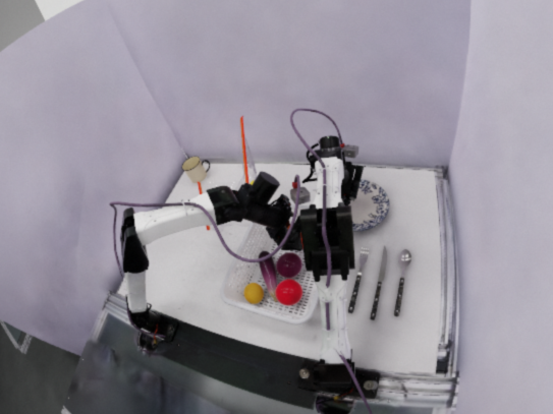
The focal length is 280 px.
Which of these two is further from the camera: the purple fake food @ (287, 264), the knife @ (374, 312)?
The purple fake food
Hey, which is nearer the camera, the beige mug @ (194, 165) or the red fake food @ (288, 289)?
The red fake food
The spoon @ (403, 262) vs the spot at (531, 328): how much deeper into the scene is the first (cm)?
48.5 cm
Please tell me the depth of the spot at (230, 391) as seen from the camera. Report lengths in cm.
63.6 cm
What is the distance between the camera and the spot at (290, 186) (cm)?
105.7 cm
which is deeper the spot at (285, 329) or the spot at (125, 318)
The spot at (125, 318)
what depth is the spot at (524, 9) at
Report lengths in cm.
23.3 cm
